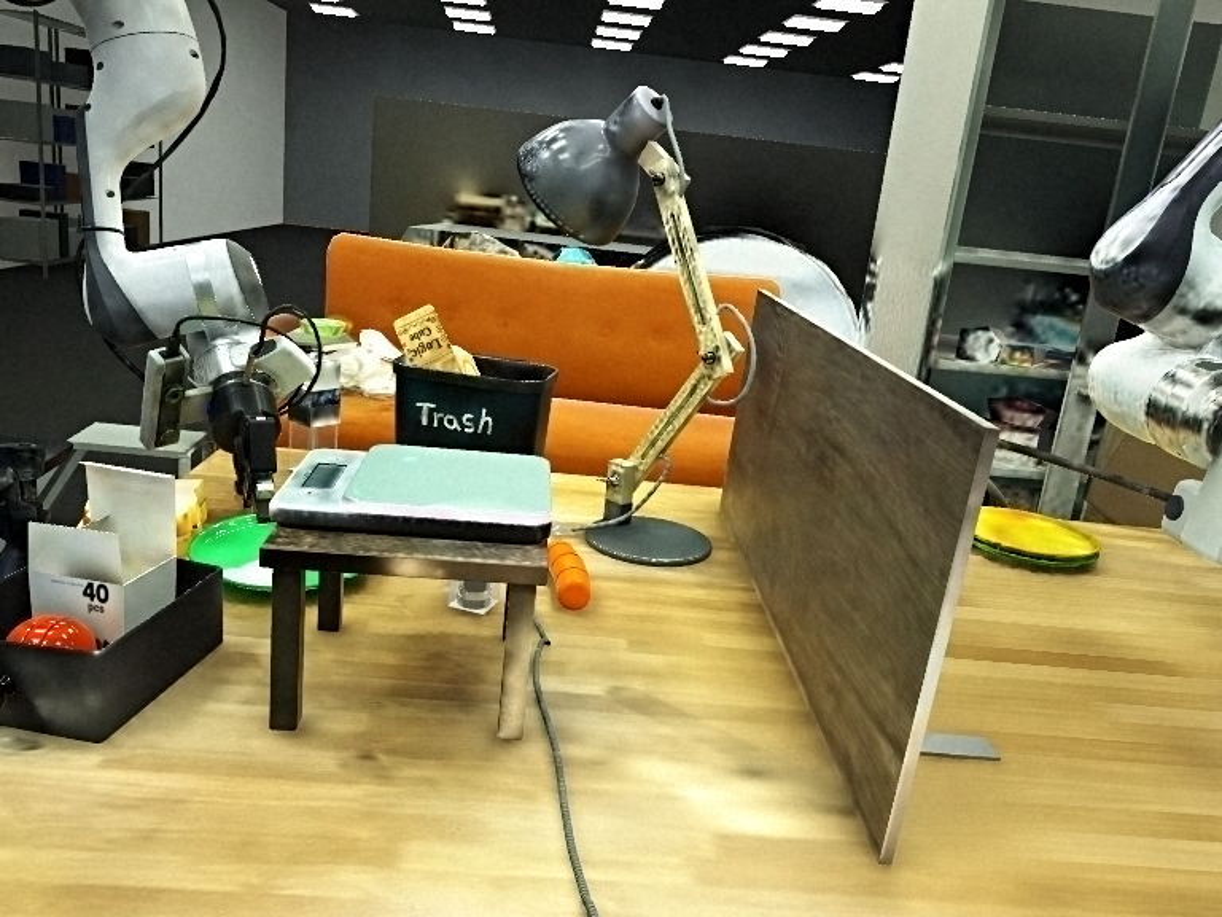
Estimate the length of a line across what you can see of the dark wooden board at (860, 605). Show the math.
Real size: about 36.2 cm
Opposite edges: (860, 347), (860, 823)
Apparent size = 823 - 347 = 476 px
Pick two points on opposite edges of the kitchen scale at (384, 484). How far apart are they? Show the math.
Real size: about 19.8 cm
Opposite edges: (285, 482), (552, 501)
Apparent size = sqrt((552 - 285)^2 + (501 - 482)^2) = 268 px
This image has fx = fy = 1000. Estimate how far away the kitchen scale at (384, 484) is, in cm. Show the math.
Distance from the camera = focal length * real size / apparent size = 1000 * 19.8 / 268 = 73.9 cm
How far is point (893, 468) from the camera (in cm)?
70.4
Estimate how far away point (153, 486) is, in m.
0.78
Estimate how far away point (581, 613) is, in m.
0.97
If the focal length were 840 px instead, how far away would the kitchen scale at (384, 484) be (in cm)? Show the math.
Distance from the camera = focal length * real size / apparent size = 840 * 19.8 / 268 = 62.1 cm
